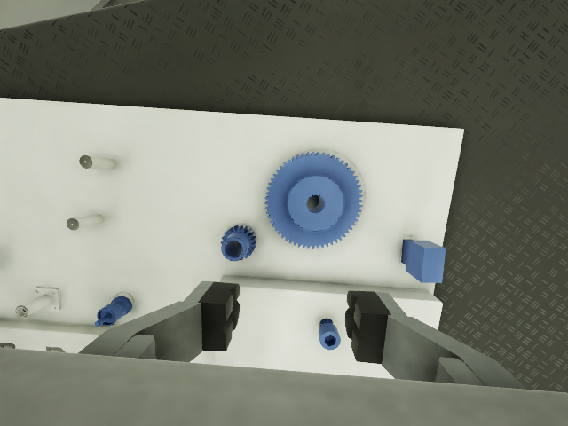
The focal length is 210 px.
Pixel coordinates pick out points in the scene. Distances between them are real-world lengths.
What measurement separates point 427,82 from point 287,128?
0.313 ft

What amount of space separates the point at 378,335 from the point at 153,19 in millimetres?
208

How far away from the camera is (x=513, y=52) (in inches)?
5.31

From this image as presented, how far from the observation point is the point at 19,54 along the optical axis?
5.51 inches

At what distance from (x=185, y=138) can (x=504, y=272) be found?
0.246m

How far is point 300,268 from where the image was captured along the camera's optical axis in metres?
0.152

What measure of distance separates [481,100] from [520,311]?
0.515 ft

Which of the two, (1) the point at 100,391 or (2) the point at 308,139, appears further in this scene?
(2) the point at 308,139

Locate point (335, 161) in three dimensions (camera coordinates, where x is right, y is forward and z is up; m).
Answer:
(0.032, 0.131, 0.032)

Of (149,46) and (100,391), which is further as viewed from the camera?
(149,46)

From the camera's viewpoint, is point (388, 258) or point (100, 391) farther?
point (388, 258)

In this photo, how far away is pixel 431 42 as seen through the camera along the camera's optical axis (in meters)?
0.135

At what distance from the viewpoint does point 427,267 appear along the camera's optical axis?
123 mm

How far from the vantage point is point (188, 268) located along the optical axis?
15.4cm

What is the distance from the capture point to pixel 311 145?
13.9 cm

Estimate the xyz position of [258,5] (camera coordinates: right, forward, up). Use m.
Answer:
(-0.016, 0.133, 0.129)

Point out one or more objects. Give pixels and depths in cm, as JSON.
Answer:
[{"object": "small blue fastener", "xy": [329, 331], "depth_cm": 12.8}]

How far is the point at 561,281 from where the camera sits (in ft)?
0.514
